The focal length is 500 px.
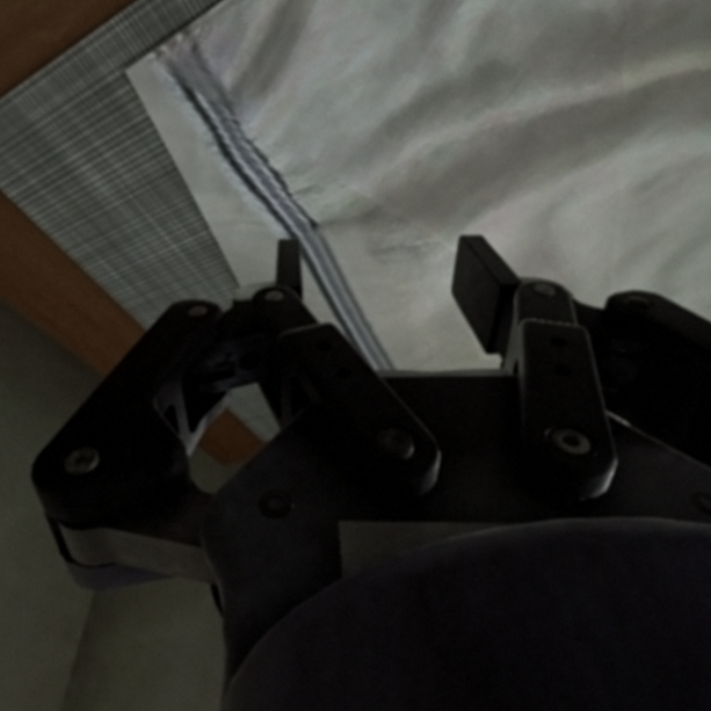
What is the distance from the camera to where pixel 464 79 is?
0.223 metres

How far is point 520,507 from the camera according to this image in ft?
0.258

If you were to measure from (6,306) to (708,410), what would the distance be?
64.0 centimetres

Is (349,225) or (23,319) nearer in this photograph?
(349,225)

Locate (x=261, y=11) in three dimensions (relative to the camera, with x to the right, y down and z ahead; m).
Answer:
(-0.040, -0.145, 0.194)

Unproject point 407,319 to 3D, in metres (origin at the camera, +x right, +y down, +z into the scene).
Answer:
(0.030, -0.027, 0.341)

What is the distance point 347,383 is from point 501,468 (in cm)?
2.7

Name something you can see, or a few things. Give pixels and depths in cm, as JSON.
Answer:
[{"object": "woven mat", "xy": [133, 197], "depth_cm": 25.9}]

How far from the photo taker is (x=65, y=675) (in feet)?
1.655

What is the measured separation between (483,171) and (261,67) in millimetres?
119

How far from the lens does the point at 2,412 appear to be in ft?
1.640

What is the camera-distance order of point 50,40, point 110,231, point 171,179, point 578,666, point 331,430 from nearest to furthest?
point 578,666 → point 331,430 → point 50,40 → point 171,179 → point 110,231

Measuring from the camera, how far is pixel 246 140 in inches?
9.33

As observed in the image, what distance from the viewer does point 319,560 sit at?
68mm

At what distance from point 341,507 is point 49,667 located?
1.934ft

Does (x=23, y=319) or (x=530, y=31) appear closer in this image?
(x=530, y=31)

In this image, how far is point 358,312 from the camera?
1.095 feet

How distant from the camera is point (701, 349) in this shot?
4.39 inches
